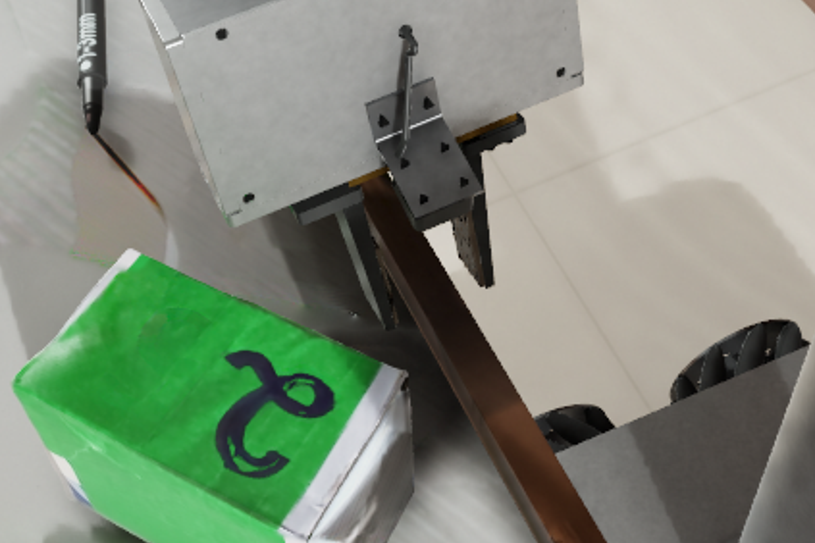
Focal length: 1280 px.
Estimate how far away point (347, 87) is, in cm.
45.5
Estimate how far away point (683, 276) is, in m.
1.75
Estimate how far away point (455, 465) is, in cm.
54.7
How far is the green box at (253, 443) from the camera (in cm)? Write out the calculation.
Actual size ≈ 15.3 cm
Edges: (56, 335), (397, 523)
Size in the image = √((397 − 56)² + (523 − 335)²) = 389 px
Depth = focal length × actual size ÷ size in the image = 1280 × 15.3 ÷ 389 = 50.3 cm
